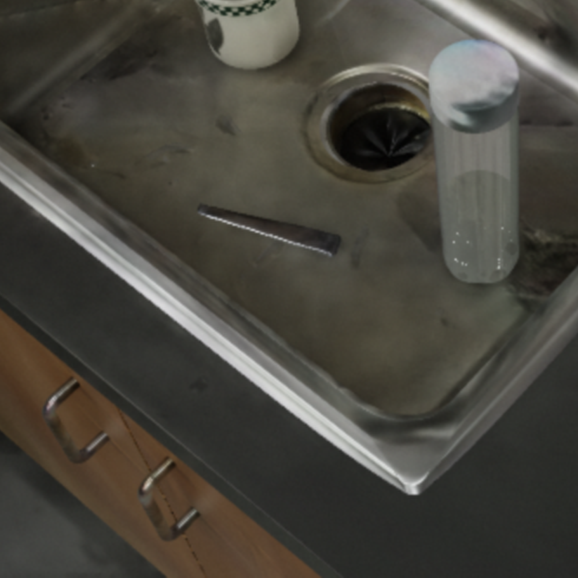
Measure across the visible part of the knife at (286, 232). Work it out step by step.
Actual size ≈ 11.4 cm
Endpoints: (198, 211), (340, 246)
Apparent size = √((340 - 198)² + (246 - 211)²) = 146 px
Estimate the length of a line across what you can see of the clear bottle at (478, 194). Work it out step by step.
Actual size ≈ 5.5 cm
Endpoints: (437, 194), (518, 194)
Apparent size = 518 - 437 = 81 px
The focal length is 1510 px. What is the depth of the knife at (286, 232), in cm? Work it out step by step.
Depth = focal length · actual size / apparent size = 1510 · 11.4 / 146 = 117.9 cm
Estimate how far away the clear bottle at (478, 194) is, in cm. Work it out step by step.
Depth = focal length · actual size / apparent size = 1510 · 5.5 / 81 = 102.5 cm
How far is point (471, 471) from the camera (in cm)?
89.9
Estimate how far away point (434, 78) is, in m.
0.944
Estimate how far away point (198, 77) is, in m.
1.217
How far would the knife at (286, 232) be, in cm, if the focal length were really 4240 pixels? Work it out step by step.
Depth = focal length · actual size / apparent size = 4240 · 11.4 / 146 = 331.1 cm
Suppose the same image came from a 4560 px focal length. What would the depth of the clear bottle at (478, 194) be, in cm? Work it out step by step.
Depth = focal length · actual size / apparent size = 4560 · 5.5 / 81 = 309.6 cm
